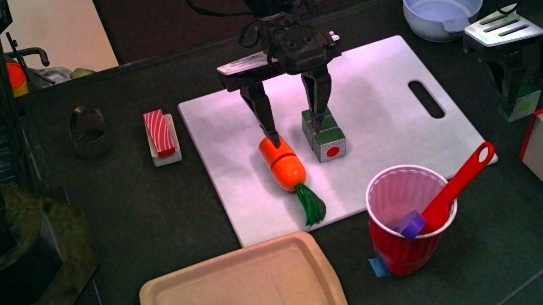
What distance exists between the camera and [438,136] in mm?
989

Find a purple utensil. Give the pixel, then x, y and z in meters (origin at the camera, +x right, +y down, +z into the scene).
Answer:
(411, 220), at (0.139, 0.068, 0.724)

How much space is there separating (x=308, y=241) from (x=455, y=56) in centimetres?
40.6

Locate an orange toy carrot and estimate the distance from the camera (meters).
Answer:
(290, 181), 0.914 meters

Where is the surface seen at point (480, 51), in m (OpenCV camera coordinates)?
(0.213, -0.104, 0.742)

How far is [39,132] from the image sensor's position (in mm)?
1041

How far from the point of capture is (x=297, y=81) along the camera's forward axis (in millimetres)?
1073

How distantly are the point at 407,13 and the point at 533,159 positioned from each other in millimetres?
312

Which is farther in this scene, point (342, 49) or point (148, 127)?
point (342, 49)

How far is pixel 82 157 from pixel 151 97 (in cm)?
14.1

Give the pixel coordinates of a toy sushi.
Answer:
(157, 124)

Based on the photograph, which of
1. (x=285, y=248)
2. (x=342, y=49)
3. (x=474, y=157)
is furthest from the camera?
(x=342, y=49)

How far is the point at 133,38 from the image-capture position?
1424 millimetres

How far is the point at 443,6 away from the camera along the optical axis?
1.171m

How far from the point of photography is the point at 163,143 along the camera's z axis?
97.0 centimetres

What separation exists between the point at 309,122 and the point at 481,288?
0.993ft

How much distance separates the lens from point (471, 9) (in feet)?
3.730

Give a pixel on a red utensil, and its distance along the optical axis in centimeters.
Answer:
(435,220), 80.4 centimeters

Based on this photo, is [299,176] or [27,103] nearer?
[299,176]

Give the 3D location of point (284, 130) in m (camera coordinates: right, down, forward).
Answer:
(0.018, -0.030, 1.011)

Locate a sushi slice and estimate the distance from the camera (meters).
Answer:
(323, 142), 0.943 meters

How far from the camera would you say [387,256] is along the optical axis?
0.822 m
